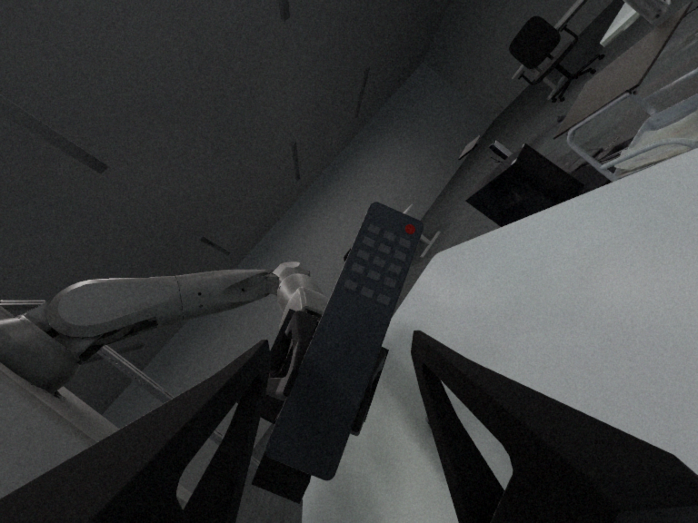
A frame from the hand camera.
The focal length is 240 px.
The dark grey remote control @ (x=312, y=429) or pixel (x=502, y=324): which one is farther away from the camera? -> Pixel (x=502, y=324).
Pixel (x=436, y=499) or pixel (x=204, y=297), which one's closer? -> Pixel (x=436, y=499).
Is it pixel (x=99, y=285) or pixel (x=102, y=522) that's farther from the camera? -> Pixel (x=99, y=285).
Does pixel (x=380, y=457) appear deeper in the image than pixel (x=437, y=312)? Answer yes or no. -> No.
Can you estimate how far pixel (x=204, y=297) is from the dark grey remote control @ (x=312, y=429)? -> 563 mm.
